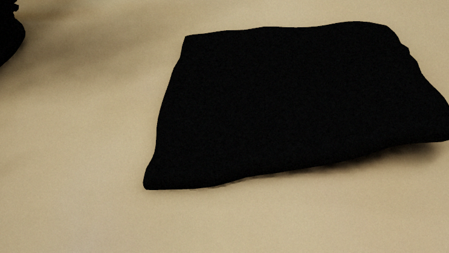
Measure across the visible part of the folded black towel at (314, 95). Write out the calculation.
Actual size ≈ 16.3 cm
Edge pixels: (158, 116), (428, 81)
Apparent size = √((428 - 158)² + (116 - 81)²) = 272 px
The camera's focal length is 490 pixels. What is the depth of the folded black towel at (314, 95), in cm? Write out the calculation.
Depth = focal length · actual size / apparent size = 490 · 16.3 / 272 = 29.4 cm
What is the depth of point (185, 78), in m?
0.338
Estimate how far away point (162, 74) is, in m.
0.359
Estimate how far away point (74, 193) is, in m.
0.269
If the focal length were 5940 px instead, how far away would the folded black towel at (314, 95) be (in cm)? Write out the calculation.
Depth = focal length · actual size / apparent size = 5940 · 16.3 / 272 = 356.0 cm
